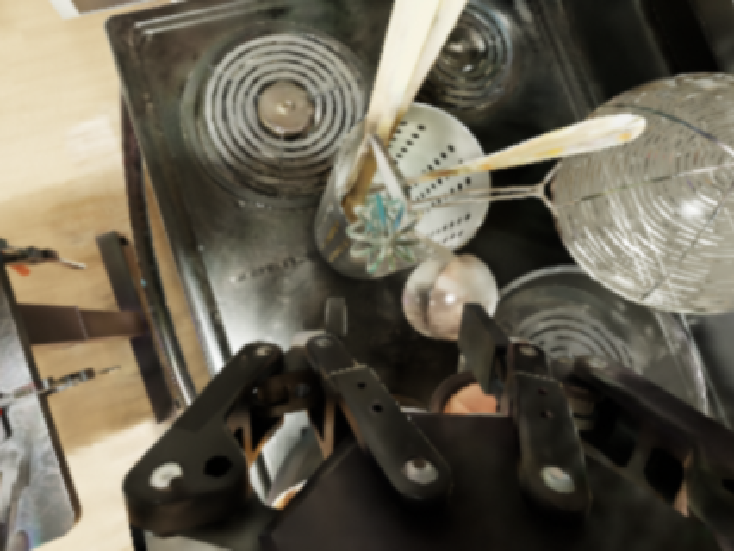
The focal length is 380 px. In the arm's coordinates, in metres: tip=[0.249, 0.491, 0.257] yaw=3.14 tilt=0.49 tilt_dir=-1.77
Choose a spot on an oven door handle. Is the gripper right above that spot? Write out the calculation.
Oven door handle: pixel (183, 371)
Where the gripper would land: (333, 319)
Gap right in the image ≈ -0.182 m
Gap up in the image ≈ -0.070 m
Image right, in the arm's axes = (cos(yaw), sin(yaw)) = (cos(3.14), sin(3.14)) = (-1.000, 0.002)
Image up, in the arm's axes = (-sin(yaw), cos(yaw)) = (-0.002, -1.000)
Move = gap right × image right + gap up × image up = -0.182 × (-1.000, 0.002) + (-0.070) × (-0.002, -1.000) = (0.182, 0.070) m
New position = tip + move = (0.249, 0.491) + (0.182, 0.070) = (0.431, 0.561) m
Length of the move = √(0.182² + 0.070²) = 0.195 m
Lined up (within 0.02 m)? 0.195 ≥ 0.02, so no
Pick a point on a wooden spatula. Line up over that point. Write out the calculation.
Wooden spatula: pixel (398, 78)
Where the gripper would land: (333, 319)
Gap right in the image ≈ 0.013 m
Gap up in the image ≈ 0.155 m
Image right, in the arm's axes = (cos(yaw), sin(yaw)) = (cos(3.14), sin(3.14)) = (-1.000, 0.002)
Image up, in the arm's axes = (-sin(yaw), cos(yaw)) = (-0.002, -1.000)
Move = gap right × image right + gap up × image up = 0.013 × (-1.000, 0.002) + 0.155 × (-0.002, -1.000) = (-0.013, -0.155) m
New position = tip + move = (0.249, 0.491) + (-0.013, -0.155) = (0.236, 0.336) m
Length of the move = √((-0.013)² + (-0.155)²) = 0.156 m
Lined up before moving (within 0.02 m)? 0.156 ≥ 0.02, so no
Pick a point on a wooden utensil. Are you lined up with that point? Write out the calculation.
Wooden utensil: pixel (602, 135)
Where the gripper would land: (333, 319)
Gap right in the image ≈ 0.122 m
Gap up in the image ≈ 0.108 m
Image right, in the arm's axes = (cos(yaw), sin(yaw)) = (cos(3.14), sin(3.14)) = (-1.000, 0.002)
Image up, in the arm's axes = (-sin(yaw), cos(yaw)) = (-0.002, -1.000)
Move = gap right × image right + gap up × image up = 0.122 × (-1.000, 0.002) + 0.108 × (-0.002, -1.000) = (-0.122, -0.108) m
New position = tip + move = (0.249, 0.491) + (-0.122, -0.108) = (0.127, 0.383) m
Length of the move = √((-0.122)² + (-0.108)²) = 0.163 m
Lined up (within 0.02 m)? 0.163 ≥ 0.02, so no
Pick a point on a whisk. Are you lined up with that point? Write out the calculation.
Whisk: pixel (381, 209)
Where the gripper would land: (333, 319)
Gap right in the image ≈ 0.004 m
Gap up in the image ≈ 0.068 m
Image right, in the arm's axes = (cos(yaw), sin(yaw)) = (cos(3.14), sin(3.14)) = (-1.000, 0.002)
Image up, in the arm's axes = (-sin(yaw), cos(yaw)) = (-0.002, -1.000)
Move = gap right × image right + gap up × image up = 0.004 × (-1.000, 0.002) + 0.068 × (-0.002, -1.000) = (-0.004, -0.068) m
New position = tip + move = (0.249, 0.491) + (-0.004, -0.068) = (0.245, 0.423) m
Length of the move = √((-0.004)² + (-0.068)²) = 0.068 m
Lined up (within 0.02 m)? 0.068 ≥ 0.02, so no
